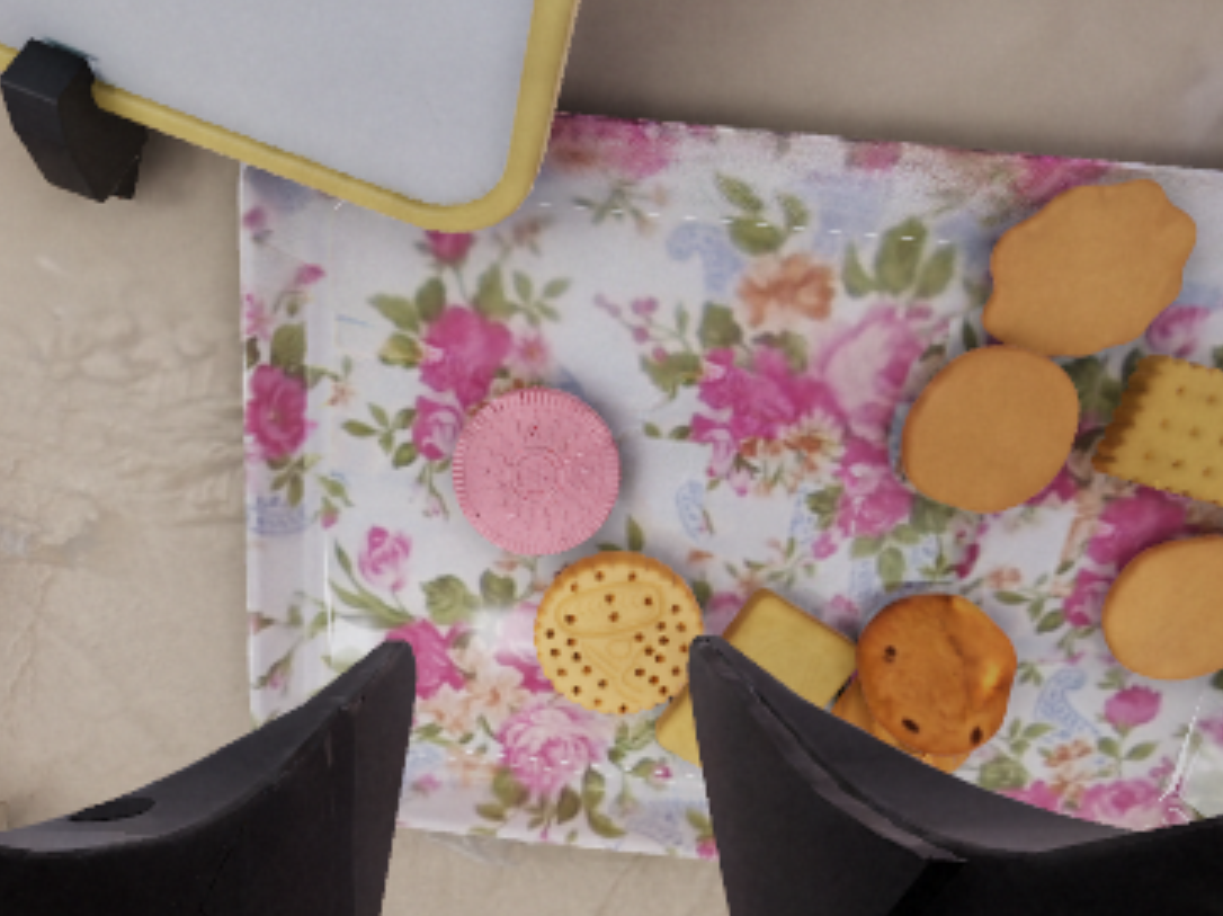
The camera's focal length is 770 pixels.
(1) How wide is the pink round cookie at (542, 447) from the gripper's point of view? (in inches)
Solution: 1.8 in
